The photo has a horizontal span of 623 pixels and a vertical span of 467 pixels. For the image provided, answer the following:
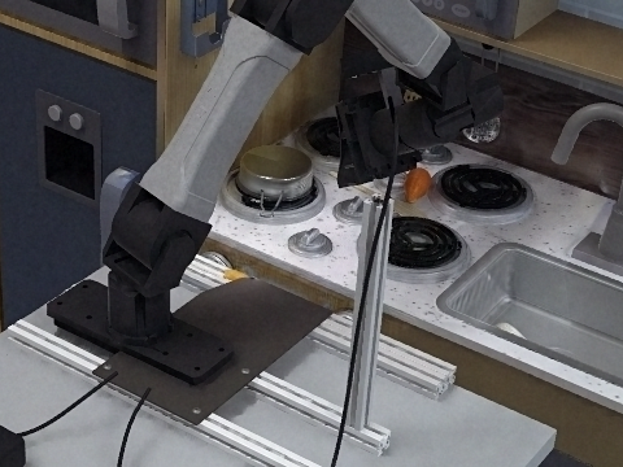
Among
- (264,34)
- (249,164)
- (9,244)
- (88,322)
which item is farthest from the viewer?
(9,244)

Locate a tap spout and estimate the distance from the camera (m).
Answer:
(588, 112), 1.693 m

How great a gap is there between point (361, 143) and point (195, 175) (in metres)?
0.350

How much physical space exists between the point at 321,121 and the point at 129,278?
587mm

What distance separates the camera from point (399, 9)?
1.554 m

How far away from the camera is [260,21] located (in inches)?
58.12

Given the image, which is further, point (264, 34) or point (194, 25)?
point (194, 25)

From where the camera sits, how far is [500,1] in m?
1.708

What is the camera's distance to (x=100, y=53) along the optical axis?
70.69 inches

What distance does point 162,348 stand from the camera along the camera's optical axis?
1.513 meters

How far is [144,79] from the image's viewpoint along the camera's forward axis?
5.826ft

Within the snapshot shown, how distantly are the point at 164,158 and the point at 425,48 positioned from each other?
0.317 metres

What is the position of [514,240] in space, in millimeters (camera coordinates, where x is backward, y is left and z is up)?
(-1816, -245, -9)

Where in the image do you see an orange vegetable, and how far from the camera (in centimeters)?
[419, 179], 186.9 centimeters

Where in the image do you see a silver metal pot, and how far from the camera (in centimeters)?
(274, 175), 181.5 centimeters

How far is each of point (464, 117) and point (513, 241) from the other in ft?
0.632

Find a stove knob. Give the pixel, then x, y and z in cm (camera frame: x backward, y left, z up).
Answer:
(317, 243), at (-176.3, -0.7, -1.1)

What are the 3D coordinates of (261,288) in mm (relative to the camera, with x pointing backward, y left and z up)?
(-1637, 54, -60)

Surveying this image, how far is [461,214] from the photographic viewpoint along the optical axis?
6.052 ft

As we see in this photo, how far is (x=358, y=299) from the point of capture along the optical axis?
1374mm

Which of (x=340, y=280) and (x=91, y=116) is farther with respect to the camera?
(x=91, y=116)
